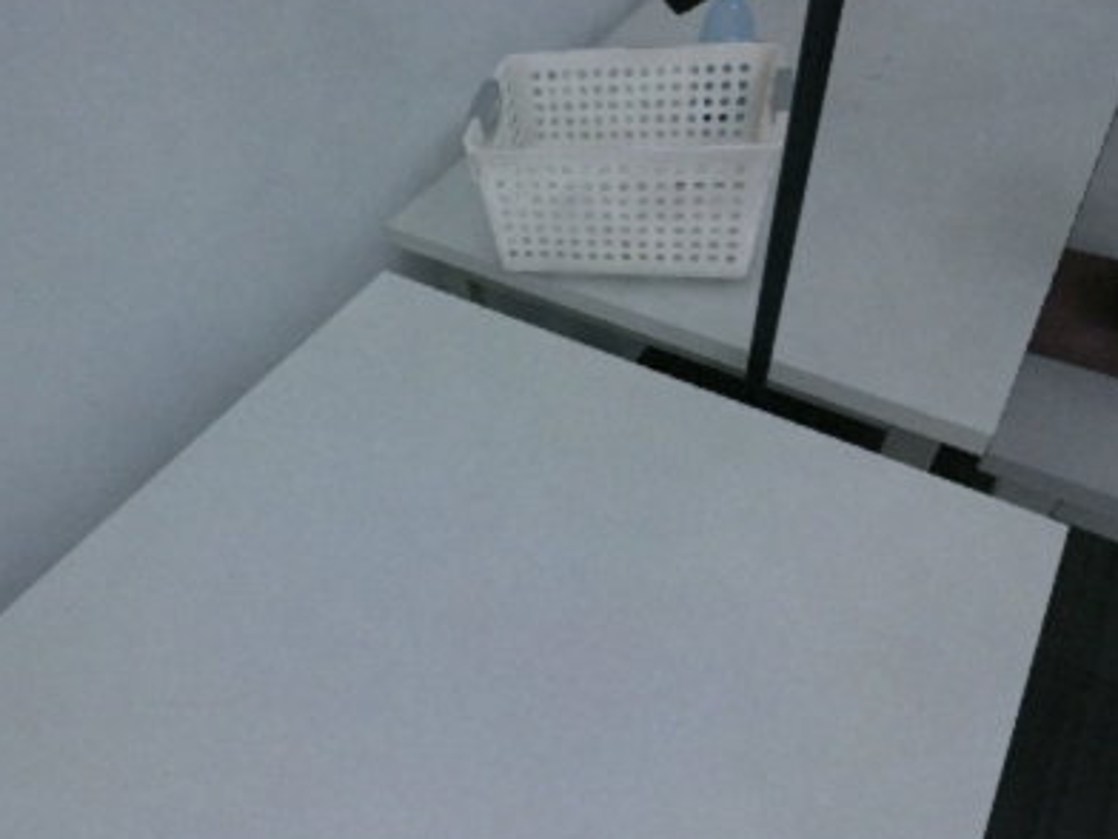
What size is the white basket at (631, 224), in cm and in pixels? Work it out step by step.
True size ≈ 24.8 cm
Opposite edges: (465, 150), (775, 160)
Size in the image = √((775 − 465)² + (160 − 150)²) = 310 px
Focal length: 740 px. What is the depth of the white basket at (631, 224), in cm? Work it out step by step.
Depth = focal length × true size ÷ size in the image = 740 × 24.8 ÷ 310 = 59.2 cm
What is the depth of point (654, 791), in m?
0.406
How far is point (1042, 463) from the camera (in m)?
0.548
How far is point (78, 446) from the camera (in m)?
0.615
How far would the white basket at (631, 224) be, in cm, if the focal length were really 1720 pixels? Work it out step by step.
Depth = focal length × true size ÷ size in the image = 1720 × 24.8 ÷ 310 = 137.6 cm
